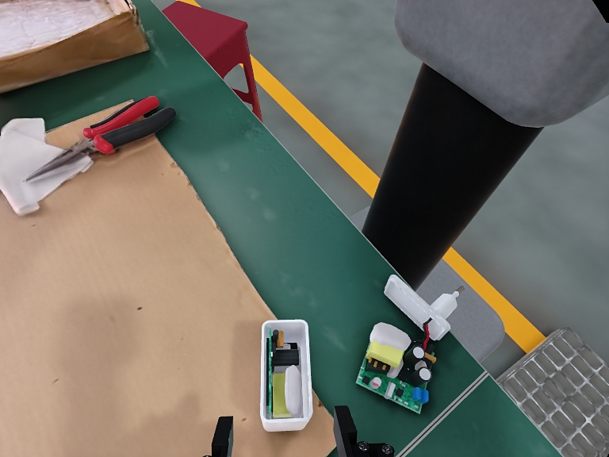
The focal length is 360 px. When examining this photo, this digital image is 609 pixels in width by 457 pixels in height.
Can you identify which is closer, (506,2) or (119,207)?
(506,2)

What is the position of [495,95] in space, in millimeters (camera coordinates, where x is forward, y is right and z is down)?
(263, 140, -97)

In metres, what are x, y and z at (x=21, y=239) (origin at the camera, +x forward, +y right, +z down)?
(0.317, -0.249, 0.009)

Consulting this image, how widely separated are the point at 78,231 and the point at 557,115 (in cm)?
39.6

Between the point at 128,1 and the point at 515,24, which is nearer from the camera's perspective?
the point at 515,24

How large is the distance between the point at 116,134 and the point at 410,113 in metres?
0.303

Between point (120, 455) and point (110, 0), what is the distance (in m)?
0.622

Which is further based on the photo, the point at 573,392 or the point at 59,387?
the point at 573,392

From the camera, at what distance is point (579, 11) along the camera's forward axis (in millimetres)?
201

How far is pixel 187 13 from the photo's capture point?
113.7 centimetres

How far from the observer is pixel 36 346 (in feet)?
0.880

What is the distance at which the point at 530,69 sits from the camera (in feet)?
0.768

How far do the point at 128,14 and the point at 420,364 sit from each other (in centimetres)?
50.6

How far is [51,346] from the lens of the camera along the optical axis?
26.9 cm

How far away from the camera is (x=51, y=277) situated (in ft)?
0.981

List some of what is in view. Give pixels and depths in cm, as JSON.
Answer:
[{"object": "white charger casing", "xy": [279, 382], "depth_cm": 22.8}, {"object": "white cloth", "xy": [17, 149], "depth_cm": 37.2}]

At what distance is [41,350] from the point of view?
26.7cm

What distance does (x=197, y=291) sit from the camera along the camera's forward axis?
30.1 cm
